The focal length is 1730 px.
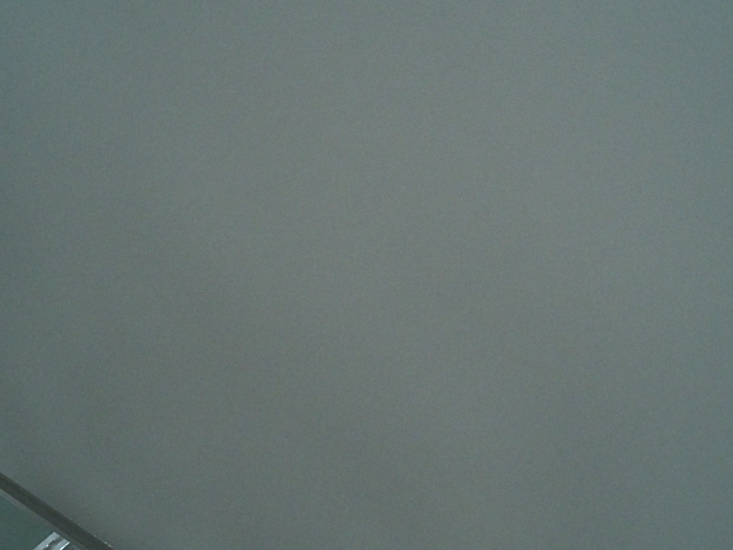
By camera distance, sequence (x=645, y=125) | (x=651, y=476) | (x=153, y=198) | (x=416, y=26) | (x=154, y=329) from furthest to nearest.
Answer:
(x=154, y=329), (x=153, y=198), (x=651, y=476), (x=416, y=26), (x=645, y=125)

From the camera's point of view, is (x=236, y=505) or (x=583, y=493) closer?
(x=583, y=493)

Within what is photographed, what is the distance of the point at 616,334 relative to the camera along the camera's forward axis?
39.83 inches

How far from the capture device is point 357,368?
1192mm

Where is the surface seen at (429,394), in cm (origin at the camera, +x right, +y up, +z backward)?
(4.2, -8.0, -115.6)

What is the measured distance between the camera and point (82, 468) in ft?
5.100

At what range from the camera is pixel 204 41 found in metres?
1.106

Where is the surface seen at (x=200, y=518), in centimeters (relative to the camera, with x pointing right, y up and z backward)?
(-14.0, -20.6, -146.2)

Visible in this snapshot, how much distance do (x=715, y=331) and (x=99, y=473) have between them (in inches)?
28.92

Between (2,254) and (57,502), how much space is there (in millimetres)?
309

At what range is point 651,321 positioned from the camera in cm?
98.8

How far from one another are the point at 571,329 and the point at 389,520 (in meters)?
0.301

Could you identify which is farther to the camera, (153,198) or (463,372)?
(153,198)

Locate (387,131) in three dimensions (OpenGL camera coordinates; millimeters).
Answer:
(12, 87, -1042)

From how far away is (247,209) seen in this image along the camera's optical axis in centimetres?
117.3

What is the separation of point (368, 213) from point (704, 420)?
0.813 ft

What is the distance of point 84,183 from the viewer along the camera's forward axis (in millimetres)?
1286

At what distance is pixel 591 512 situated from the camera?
111.6 centimetres

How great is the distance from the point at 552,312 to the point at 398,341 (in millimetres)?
144

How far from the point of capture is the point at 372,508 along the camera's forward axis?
127.9 centimetres

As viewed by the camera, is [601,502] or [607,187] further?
[601,502]

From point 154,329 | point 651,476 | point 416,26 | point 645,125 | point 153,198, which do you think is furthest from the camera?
point 154,329

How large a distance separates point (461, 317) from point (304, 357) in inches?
6.77
